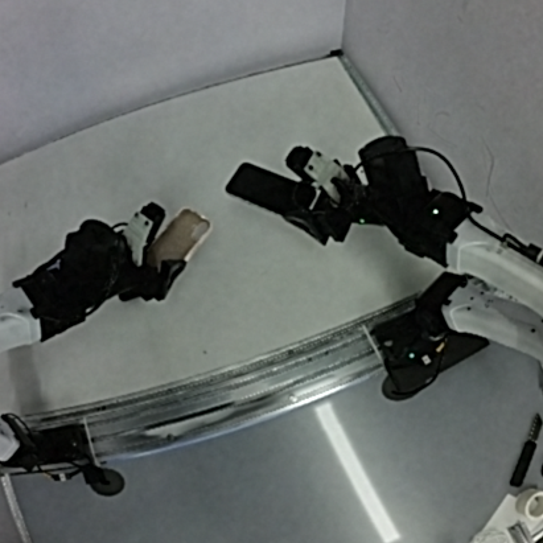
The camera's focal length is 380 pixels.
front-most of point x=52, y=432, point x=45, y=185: Point x=52, y=432.
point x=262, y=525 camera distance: 58.2cm.
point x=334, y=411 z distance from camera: 63.9cm.
